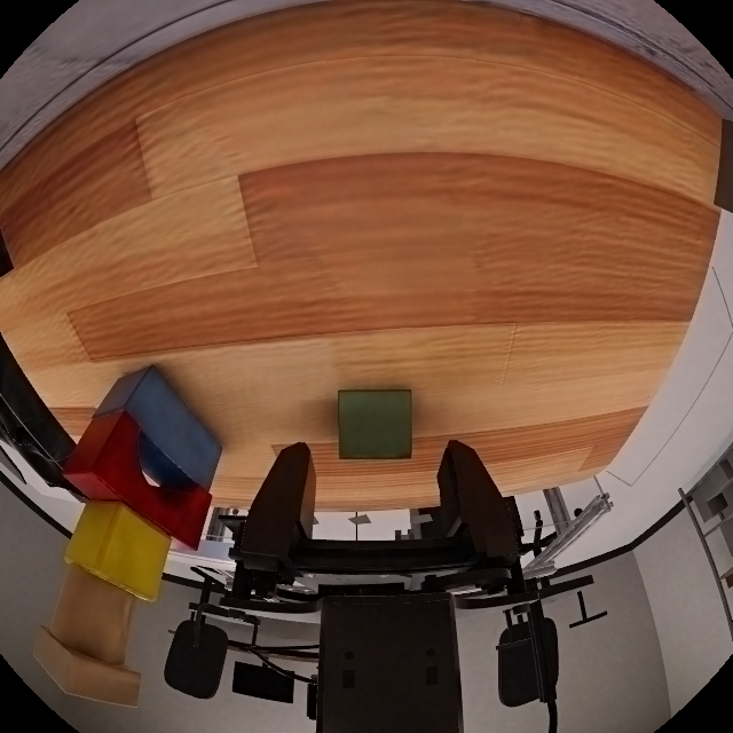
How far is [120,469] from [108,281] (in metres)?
0.071

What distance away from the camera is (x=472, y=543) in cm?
8.3

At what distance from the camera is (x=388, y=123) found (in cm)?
6.8

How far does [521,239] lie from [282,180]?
75 millimetres

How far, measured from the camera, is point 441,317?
0.107 meters

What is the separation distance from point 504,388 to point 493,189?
0.268 ft

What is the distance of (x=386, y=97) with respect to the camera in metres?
0.064

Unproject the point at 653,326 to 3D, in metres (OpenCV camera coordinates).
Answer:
(0.134, -0.018, 0.106)

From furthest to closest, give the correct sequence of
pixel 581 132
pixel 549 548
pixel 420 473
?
pixel 549 548 → pixel 420 473 → pixel 581 132

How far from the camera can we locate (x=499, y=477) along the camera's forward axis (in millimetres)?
174

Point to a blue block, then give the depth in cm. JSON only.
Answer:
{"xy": [147, 400], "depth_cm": 11.0}

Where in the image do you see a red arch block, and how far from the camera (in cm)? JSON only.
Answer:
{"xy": [117, 466], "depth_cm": 8.4}

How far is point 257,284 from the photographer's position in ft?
0.324

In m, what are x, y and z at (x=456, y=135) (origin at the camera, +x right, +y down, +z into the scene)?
(0.025, -0.063, 0.070)

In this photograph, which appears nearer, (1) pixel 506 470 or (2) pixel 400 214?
(2) pixel 400 214

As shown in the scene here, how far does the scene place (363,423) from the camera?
12.5 centimetres

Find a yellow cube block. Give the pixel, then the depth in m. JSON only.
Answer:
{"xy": [113, 528], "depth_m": 0.074}

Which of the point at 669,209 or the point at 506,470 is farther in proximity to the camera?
the point at 506,470

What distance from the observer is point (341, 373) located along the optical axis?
0.123m

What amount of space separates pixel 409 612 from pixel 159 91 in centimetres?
14.9
